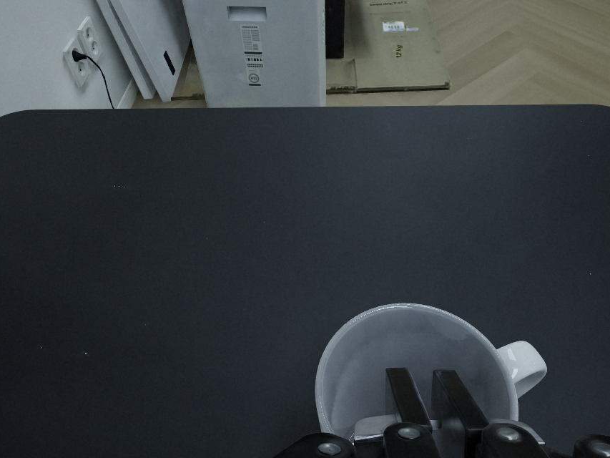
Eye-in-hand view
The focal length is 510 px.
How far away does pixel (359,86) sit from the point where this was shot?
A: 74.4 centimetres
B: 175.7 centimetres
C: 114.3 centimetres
B: 175.7 centimetres
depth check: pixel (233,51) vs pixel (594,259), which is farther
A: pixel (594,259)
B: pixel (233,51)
B: pixel (233,51)
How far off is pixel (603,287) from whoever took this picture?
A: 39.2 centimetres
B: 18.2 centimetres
A: 39.2 centimetres
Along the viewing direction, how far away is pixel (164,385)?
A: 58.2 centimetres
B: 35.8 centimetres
B: 35.8 centimetres
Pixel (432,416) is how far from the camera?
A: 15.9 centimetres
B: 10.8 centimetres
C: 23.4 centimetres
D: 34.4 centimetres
A: 15.9 centimetres
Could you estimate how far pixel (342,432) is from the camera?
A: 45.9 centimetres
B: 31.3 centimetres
B: 31.3 centimetres
